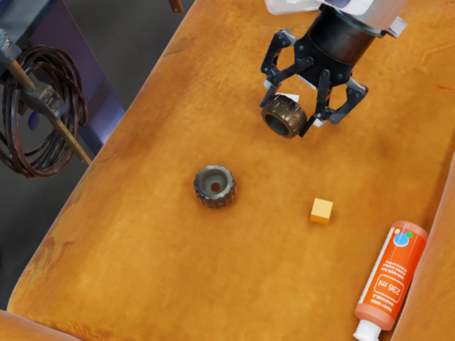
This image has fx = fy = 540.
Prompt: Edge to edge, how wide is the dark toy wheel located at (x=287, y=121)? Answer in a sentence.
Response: It's about 6 cm across.

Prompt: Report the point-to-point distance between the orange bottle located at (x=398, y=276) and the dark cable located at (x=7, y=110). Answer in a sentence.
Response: It comes to 51 cm.

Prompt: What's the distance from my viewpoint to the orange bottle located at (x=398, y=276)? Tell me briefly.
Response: Around 67 cm.

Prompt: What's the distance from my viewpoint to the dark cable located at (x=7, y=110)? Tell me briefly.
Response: 60 cm, roughly.

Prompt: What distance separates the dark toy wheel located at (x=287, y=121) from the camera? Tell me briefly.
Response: Maybe 71 cm.

